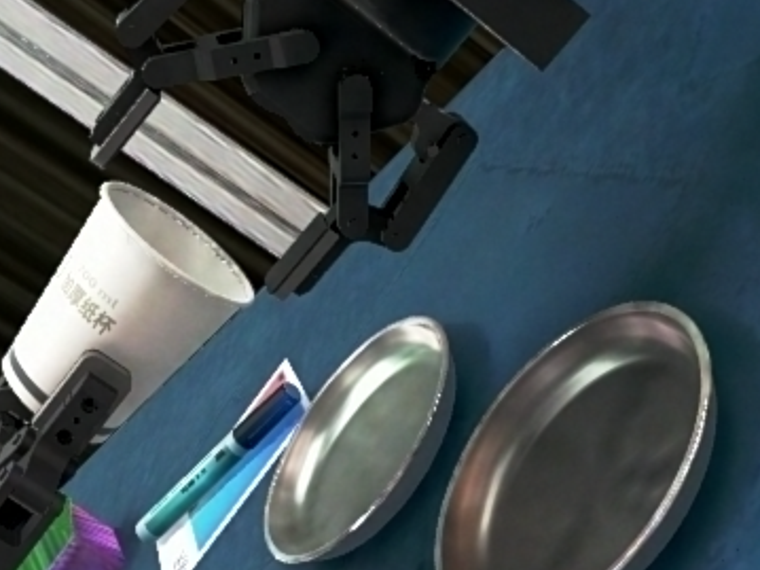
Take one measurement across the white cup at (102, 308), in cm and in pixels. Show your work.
Actual span ≈ 6.2 cm
Edges: (50, 279), (188, 357)
Span in pixels = √((188 - 50)² + (357 - 279)²) = 159 px
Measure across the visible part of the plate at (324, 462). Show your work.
Actual span ≈ 13.3 cm
Edges: (286, 561), (442, 327)
Span in pixels = √((442 - 286)² + (561 - 327)²) = 281 px
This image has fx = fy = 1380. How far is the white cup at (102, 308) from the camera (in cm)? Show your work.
Depth = focal length · actual span / span in pixels = 1380 · 6.2 / 159 = 53.8 cm
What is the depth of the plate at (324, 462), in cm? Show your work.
Depth = focal length · actual span / span in pixels = 1380 · 13.3 / 281 = 65.3 cm
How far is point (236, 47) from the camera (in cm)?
53.0
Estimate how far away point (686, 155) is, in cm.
59.3
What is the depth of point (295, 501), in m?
0.70
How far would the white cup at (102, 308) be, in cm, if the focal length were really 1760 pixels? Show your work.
Depth = focal length · actual span / span in pixels = 1760 · 6.2 / 159 = 68.6 cm
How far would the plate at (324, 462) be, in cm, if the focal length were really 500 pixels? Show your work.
Depth = focal length · actual span / span in pixels = 500 · 13.3 / 281 = 23.7 cm
